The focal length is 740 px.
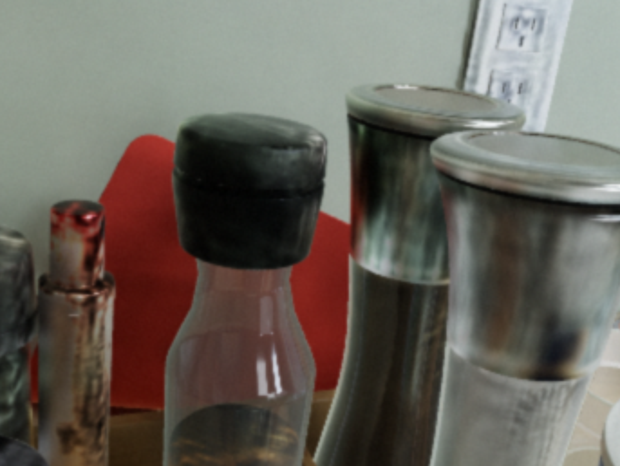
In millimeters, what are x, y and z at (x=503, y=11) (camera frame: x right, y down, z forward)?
(115, -132, 431)

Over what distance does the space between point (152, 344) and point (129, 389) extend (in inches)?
1.27

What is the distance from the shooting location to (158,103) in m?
0.381

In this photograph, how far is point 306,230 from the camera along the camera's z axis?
0.827ft

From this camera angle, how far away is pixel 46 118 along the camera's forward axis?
363 mm

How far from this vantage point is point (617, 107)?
497 millimetres

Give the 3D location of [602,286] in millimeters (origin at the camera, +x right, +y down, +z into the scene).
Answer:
(77, 14, 195)

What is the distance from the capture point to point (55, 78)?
0.358m

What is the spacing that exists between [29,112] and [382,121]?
0.647ft

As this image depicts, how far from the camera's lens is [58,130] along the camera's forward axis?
368 mm

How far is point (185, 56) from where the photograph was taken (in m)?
0.377

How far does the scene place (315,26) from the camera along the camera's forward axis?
15.63 inches

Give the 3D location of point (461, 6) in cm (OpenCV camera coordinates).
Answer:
(8.9, -13.3, 42.6)

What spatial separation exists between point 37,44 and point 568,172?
0.873ft

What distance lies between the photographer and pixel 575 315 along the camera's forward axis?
197mm
